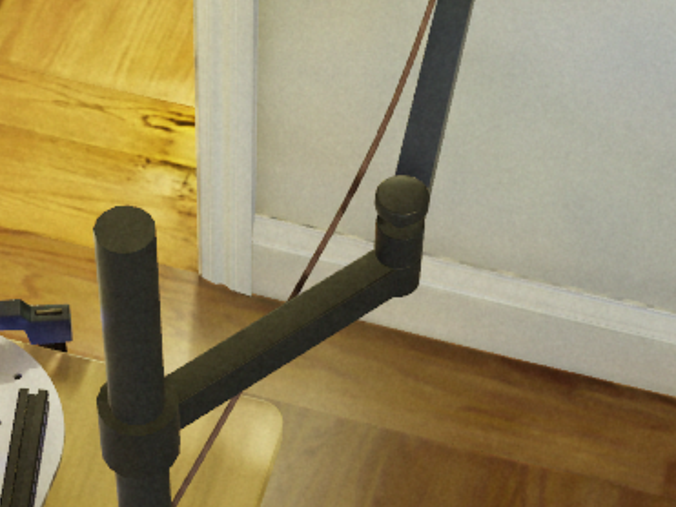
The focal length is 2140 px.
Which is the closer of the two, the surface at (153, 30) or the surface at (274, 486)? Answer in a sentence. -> The surface at (274, 486) is the nearer one.
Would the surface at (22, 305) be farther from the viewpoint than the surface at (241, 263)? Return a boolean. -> false
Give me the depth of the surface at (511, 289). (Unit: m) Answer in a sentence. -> The depth is 2.42m.
